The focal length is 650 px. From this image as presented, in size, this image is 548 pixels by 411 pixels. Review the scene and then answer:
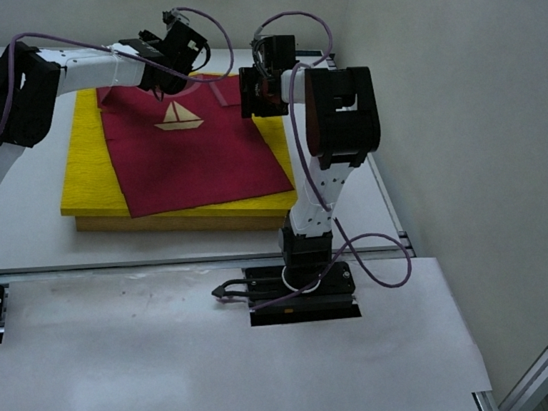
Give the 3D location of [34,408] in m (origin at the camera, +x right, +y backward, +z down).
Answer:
(-0.360, -0.976, 0.305)

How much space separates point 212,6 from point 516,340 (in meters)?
1.077

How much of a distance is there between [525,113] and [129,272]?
0.734m

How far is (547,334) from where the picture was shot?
974 mm

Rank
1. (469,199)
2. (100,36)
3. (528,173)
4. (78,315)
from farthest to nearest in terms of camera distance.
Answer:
(100,36), (469,199), (78,315), (528,173)

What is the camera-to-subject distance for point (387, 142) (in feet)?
4.960

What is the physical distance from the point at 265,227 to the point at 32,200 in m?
0.461

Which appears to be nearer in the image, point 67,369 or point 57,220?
point 67,369

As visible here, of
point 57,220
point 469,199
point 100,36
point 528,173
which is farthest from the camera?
point 100,36

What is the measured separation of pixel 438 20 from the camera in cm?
124.1

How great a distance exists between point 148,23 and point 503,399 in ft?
3.887

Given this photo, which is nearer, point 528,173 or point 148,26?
point 528,173

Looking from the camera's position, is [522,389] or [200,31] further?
[200,31]

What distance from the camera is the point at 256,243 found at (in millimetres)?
1274

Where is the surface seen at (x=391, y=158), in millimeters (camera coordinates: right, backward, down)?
(270, -1493, -109)

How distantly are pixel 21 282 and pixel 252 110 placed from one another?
0.536 m

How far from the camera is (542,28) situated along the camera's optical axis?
3.097 ft

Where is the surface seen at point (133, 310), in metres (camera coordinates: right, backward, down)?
(-0.242, -1.116, 0.180)

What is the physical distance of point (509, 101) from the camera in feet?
3.388

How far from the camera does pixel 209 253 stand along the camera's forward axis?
1241 mm

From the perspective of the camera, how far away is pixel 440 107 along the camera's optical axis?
4.111 ft

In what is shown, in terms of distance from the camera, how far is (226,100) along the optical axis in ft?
4.648

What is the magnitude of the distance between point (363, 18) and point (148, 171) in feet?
2.333
